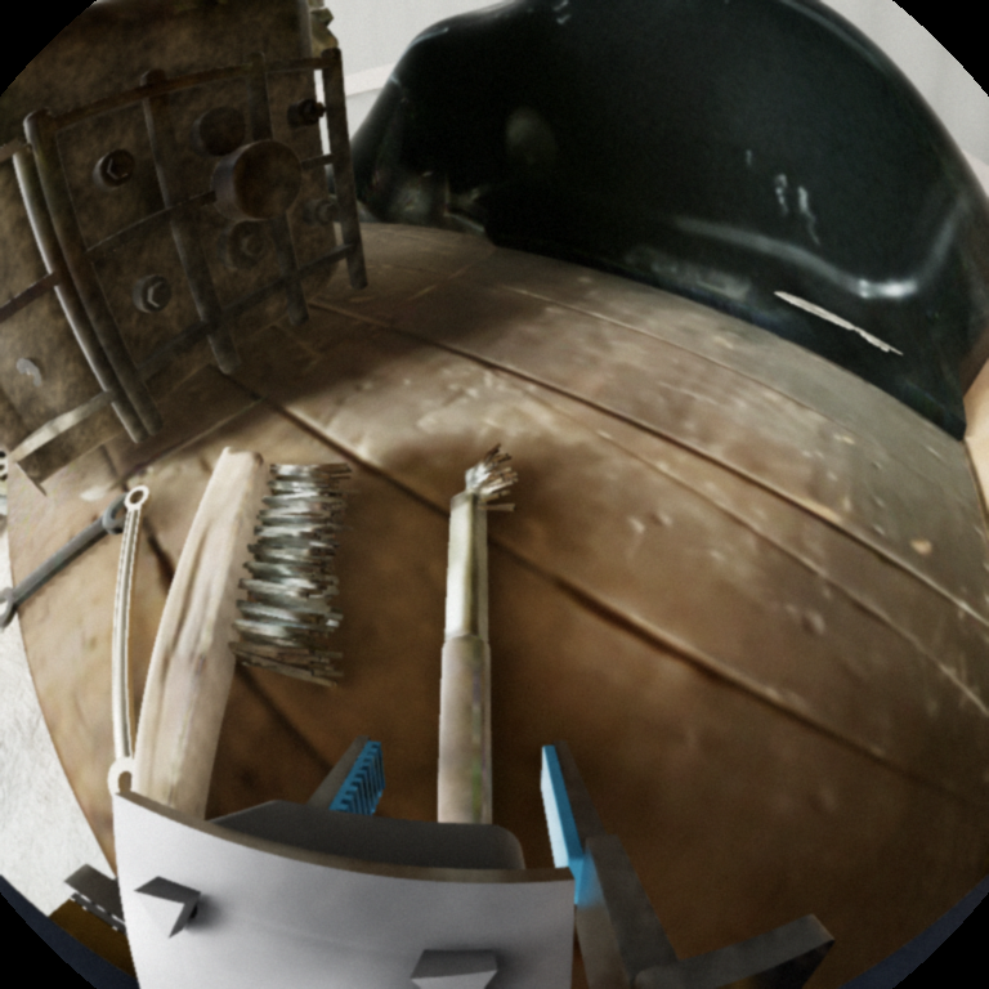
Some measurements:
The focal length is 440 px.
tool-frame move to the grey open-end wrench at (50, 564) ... Left 0.24 m, then up 0.04 m, then forward 0.04 m.
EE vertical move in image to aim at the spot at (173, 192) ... Up.
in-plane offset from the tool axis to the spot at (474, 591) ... Right 0.00 m, then up 0.05 m.
